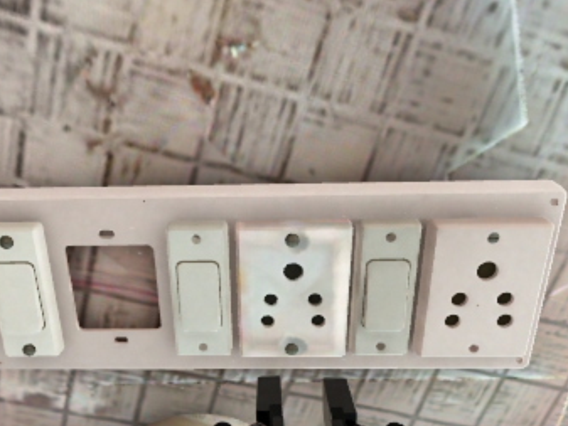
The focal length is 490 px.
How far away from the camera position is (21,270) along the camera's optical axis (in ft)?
0.577

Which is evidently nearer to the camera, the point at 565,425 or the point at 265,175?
the point at 265,175

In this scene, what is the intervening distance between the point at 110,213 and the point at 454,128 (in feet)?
0.451

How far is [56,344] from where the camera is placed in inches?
7.45

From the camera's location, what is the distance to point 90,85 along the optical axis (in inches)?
6.99

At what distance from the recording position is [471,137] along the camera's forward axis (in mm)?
202

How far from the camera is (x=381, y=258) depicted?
183 mm

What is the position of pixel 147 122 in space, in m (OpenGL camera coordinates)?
(-0.053, 0.035, -0.184)

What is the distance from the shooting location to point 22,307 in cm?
17.9

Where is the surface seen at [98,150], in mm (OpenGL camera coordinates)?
(-72, 24, -185)

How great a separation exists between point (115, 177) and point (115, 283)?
4.7 cm

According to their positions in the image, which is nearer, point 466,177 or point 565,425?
point 466,177

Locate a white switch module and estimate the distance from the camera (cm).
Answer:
(385,270), 18.4 cm

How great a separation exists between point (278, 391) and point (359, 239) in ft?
0.201

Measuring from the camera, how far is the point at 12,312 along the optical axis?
179mm

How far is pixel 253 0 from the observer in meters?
0.176

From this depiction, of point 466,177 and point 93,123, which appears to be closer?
point 93,123

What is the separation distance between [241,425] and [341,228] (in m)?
0.119

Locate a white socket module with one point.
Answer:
[309, 275]
